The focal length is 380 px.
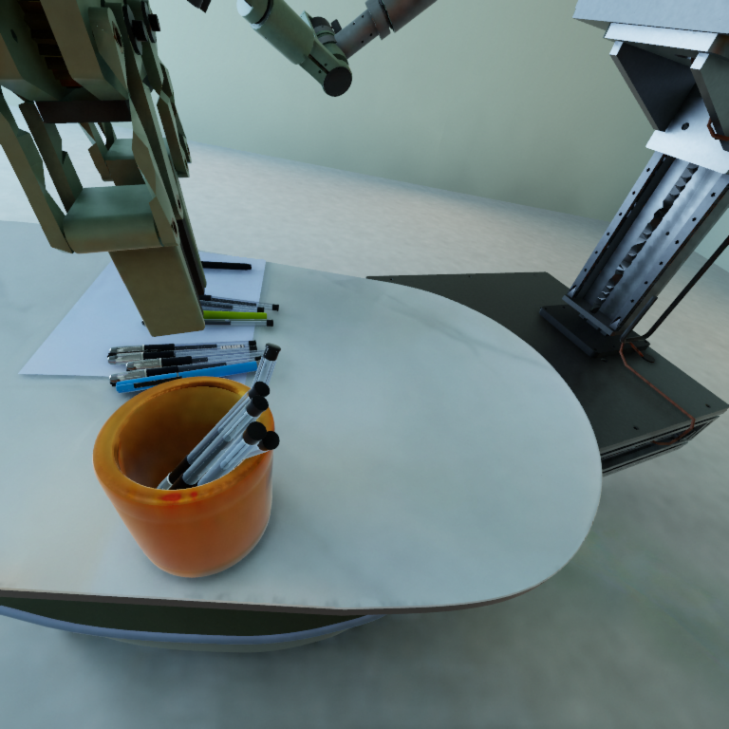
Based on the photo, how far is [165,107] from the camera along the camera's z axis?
0.144 m

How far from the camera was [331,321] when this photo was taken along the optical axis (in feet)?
1.766

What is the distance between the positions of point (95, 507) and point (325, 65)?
0.829 metres

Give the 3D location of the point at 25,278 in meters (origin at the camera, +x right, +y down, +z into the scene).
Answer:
(-0.424, -0.107, 0.479)

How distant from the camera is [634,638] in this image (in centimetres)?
75.2

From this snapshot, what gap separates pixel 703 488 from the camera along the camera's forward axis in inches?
43.19

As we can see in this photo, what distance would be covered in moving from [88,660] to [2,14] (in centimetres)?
79.0

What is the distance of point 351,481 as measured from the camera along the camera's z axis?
35.3 cm

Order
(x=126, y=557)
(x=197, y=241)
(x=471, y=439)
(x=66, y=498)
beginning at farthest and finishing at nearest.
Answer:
(x=197, y=241) > (x=471, y=439) > (x=66, y=498) > (x=126, y=557)

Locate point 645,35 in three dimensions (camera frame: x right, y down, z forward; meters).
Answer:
(0.342, -0.400, 0.466)

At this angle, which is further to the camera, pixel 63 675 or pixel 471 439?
pixel 63 675

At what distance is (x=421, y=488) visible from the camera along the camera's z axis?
0.362 meters

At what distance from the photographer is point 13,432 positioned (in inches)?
12.80

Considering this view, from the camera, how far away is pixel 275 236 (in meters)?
1.781

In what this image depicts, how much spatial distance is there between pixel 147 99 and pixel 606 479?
124.8cm

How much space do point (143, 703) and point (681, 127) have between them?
1200mm

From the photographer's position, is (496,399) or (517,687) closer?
(496,399)

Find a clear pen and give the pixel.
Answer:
[242, 354]
